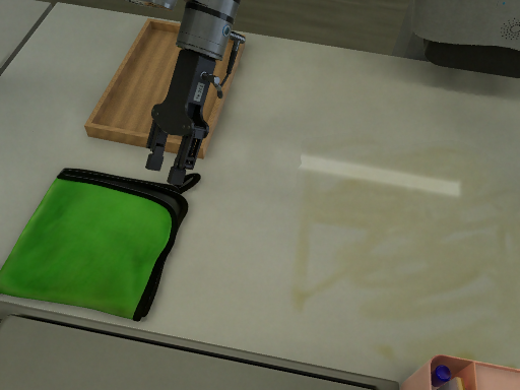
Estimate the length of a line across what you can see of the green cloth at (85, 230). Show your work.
Real span ≈ 20.1 cm
Endpoints: (29, 219), (171, 248)
Span in the image = √((171 - 29)² + (248 - 219)²) = 145 px
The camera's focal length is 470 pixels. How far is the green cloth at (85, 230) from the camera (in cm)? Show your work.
Distance = focal length × real span / span in the image = 470 × 20.1 / 145 = 65.2 cm
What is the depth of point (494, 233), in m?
0.686
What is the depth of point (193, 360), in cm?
55.4
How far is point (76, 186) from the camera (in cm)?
68.5
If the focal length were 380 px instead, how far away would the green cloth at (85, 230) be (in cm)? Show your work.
Distance = focal length × real span / span in the image = 380 × 20.1 / 145 = 52.7 cm
